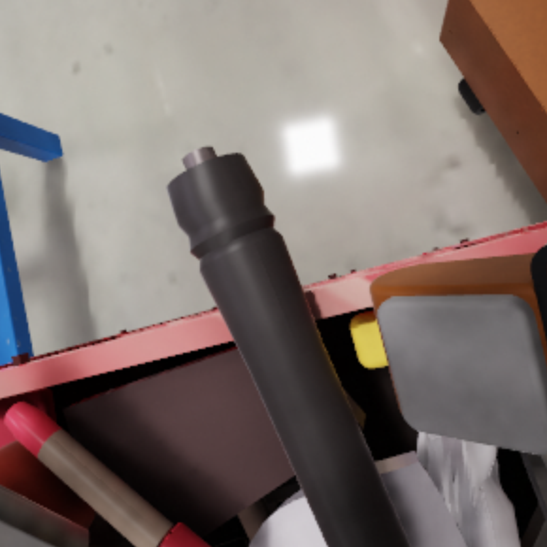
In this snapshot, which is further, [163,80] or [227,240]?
[163,80]

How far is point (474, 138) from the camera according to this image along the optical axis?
81.4 centimetres

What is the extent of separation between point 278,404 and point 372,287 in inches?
2.19

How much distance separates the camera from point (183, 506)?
182mm

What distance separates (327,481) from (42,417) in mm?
99

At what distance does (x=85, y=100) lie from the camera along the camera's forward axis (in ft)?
3.07

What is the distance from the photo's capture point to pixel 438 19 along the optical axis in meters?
0.82

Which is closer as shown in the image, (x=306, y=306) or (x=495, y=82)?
(x=306, y=306)

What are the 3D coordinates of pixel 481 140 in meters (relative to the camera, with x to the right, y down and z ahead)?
(0.299, -0.195, 0.812)

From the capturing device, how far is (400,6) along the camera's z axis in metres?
0.83

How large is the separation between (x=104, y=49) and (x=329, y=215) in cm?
49.0

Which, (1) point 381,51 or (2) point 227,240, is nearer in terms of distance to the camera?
(2) point 227,240

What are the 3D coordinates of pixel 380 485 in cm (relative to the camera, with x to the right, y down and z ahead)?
(2.6, 5.2, 14.6)

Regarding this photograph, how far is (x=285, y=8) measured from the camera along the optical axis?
0.86 metres

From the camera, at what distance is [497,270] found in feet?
0.29

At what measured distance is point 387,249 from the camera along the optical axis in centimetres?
84.2

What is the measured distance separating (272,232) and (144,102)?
0.84 meters
